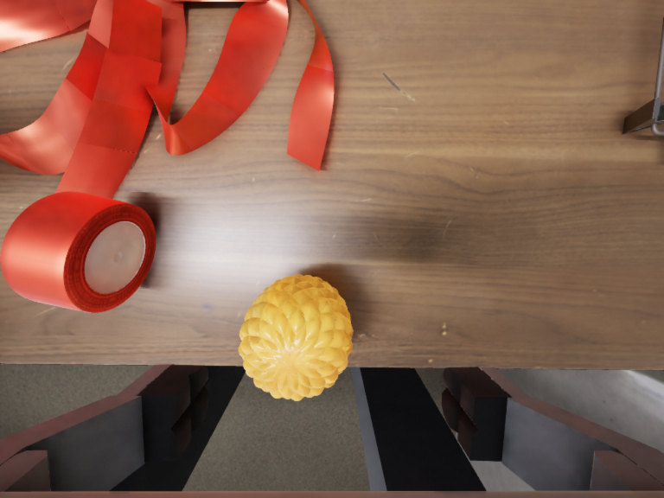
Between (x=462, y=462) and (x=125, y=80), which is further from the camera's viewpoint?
(x=462, y=462)

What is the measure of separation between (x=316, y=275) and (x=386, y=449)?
366 mm

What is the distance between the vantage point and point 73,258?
16.9cm

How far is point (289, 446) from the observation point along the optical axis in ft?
4.04

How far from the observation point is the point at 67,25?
0.23 metres

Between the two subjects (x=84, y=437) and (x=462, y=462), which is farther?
(x=462, y=462)

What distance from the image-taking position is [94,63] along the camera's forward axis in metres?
0.21

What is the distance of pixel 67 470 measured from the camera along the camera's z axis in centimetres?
5.2

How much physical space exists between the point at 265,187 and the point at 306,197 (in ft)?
0.13

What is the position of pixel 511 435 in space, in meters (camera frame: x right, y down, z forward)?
(0.045, 0.047, 0.065)

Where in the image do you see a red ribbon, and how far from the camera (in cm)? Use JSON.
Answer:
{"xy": [142, 38], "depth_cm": 19.9}

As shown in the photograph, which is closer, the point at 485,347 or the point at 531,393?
the point at 485,347

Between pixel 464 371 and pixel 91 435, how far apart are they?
9.4 cm

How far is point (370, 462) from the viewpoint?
0.50 m

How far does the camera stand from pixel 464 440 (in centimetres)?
7.0

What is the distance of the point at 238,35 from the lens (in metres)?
0.22

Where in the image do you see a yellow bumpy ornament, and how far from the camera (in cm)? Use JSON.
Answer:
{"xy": [291, 313], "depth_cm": 16.9}

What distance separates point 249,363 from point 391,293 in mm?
148

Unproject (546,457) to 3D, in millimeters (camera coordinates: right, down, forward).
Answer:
(49, 47, 59)
